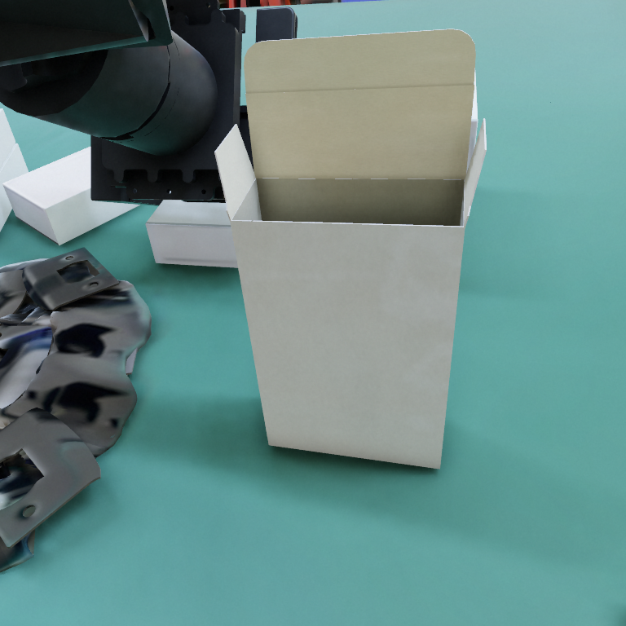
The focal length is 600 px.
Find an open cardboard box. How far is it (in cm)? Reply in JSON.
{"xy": [346, 355], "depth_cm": 21.2}
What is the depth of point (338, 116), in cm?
19.0
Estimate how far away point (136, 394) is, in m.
0.29
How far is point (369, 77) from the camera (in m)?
0.18
